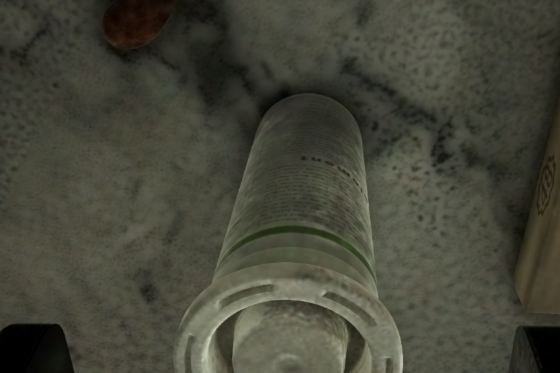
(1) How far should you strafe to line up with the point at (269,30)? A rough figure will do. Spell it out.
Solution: one centimetre left
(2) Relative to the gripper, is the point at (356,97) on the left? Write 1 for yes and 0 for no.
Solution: 0
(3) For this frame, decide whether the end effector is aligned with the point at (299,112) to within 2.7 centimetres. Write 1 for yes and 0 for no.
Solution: 1
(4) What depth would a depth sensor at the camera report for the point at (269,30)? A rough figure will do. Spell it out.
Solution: sixteen centimetres
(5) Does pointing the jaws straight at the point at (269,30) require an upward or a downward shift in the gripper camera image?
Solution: up
